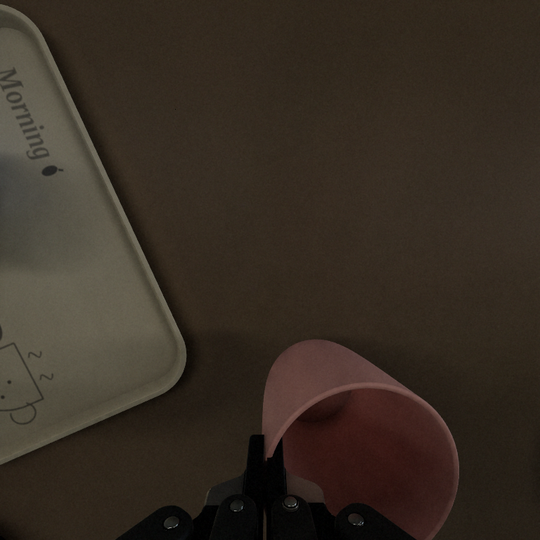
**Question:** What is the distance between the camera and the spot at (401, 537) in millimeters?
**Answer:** about 91mm

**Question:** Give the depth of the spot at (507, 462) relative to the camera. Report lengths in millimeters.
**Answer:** about 318mm

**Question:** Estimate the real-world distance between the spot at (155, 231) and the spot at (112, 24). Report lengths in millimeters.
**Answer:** about 157mm

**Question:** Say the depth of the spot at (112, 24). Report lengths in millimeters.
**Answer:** about 255mm

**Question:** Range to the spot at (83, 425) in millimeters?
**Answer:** about 263mm

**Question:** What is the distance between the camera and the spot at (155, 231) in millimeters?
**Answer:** about 271mm

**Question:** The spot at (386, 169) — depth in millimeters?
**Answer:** about 283mm

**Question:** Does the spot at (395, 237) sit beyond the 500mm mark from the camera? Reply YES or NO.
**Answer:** NO

